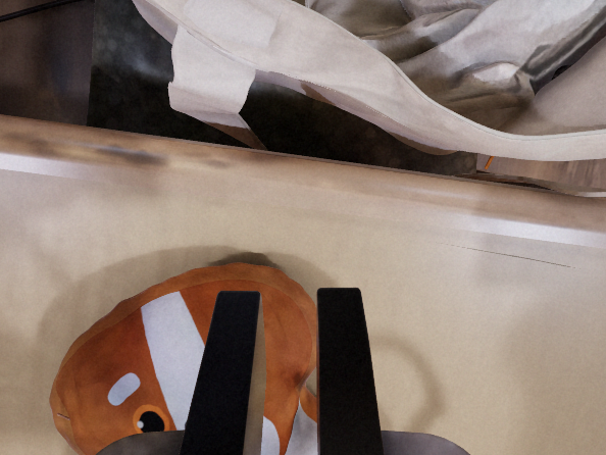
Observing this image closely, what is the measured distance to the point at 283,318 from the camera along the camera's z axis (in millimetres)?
183

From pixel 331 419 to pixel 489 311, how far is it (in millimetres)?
183

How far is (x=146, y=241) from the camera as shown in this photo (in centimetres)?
21.1

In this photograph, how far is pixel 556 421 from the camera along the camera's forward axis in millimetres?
231

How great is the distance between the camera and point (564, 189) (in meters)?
0.20

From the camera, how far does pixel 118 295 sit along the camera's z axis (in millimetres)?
216

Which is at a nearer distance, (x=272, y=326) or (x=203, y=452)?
(x=203, y=452)

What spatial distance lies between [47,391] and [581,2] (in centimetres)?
31.2

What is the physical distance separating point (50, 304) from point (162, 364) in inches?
3.31

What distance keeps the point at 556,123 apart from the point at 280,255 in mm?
147

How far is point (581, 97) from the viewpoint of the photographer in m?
0.23

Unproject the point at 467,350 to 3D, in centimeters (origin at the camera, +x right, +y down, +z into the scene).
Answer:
(7.7, 5.8, 22.3)

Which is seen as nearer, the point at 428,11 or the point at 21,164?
the point at 21,164

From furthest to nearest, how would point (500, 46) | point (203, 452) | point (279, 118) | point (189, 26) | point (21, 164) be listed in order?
point (279, 118) → point (500, 46) → point (21, 164) → point (189, 26) → point (203, 452)

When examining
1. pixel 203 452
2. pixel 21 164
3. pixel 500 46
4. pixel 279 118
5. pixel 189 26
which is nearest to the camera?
pixel 203 452

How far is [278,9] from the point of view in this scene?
183mm

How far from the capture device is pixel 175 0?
0.546ft

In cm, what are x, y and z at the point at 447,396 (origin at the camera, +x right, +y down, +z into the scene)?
(7.0, 8.2, 22.8)

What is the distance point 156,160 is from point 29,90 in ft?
2.92

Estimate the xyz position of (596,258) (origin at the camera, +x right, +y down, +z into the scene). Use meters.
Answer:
(0.131, 0.014, 0.214)

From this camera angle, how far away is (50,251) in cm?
21.2

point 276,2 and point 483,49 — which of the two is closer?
point 276,2

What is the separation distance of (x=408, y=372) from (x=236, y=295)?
17.0 centimetres
